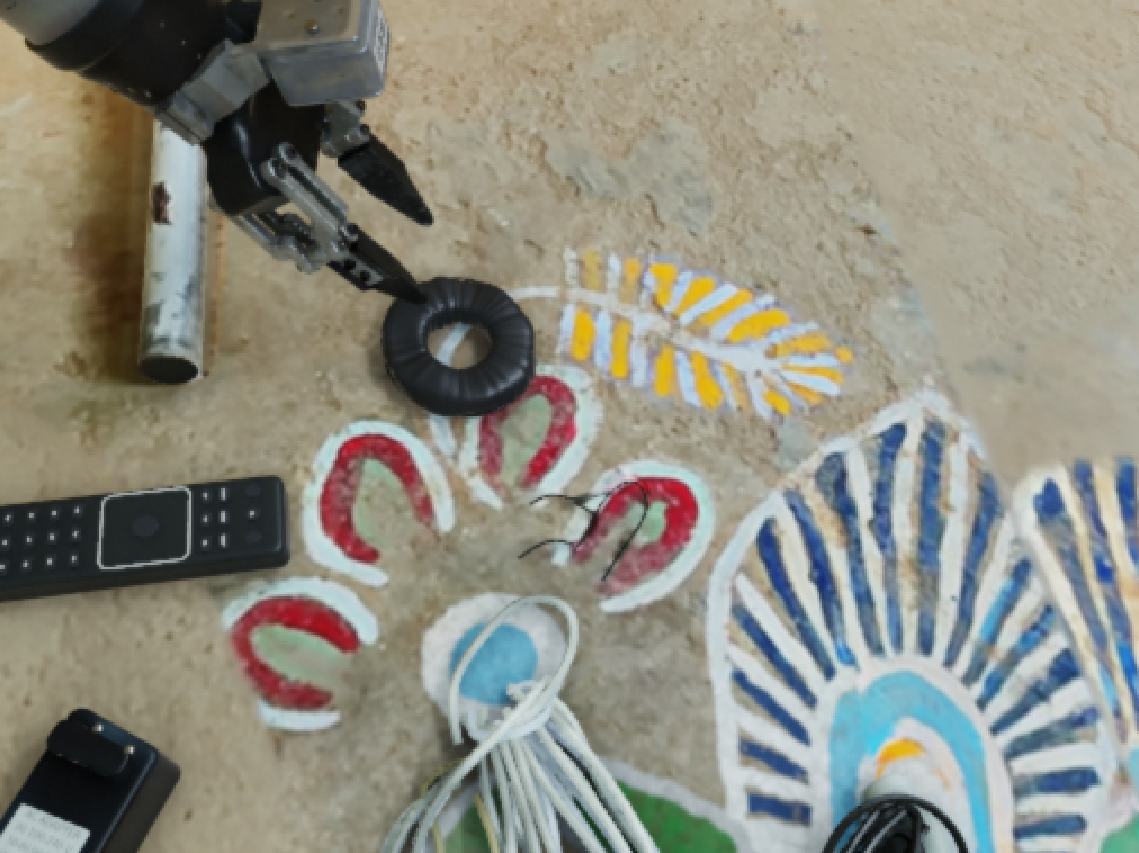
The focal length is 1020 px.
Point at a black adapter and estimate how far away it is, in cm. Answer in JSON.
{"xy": [70, 800], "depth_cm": 39.3}
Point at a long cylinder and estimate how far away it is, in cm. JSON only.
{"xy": [181, 345], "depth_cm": 51.6}
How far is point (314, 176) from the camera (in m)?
0.439
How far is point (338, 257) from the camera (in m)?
0.452
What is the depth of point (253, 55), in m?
0.392
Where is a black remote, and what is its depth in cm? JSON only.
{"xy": [147, 552], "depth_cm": 46.7}
